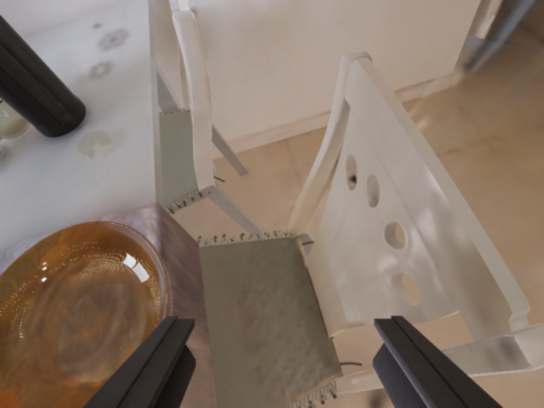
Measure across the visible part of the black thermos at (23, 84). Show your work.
Real span ≈ 10.3 cm
Edges: (5, 102), (45, 64)
Span in the image = √((45 - 5)² + (102 - 64)²) = 55 px
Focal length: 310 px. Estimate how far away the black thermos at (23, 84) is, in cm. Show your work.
Distance from the camera = focal length · real span / span in the image = 310 · 10.3 / 55 = 58.1 cm
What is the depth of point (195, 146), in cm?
75.8
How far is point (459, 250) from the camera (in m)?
0.26
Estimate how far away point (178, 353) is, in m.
0.11
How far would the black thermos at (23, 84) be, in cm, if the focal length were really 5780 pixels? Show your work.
Distance from the camera = focal length · real span / span in the image = 5780 · 10.3 / 55 = 1082.4 cm
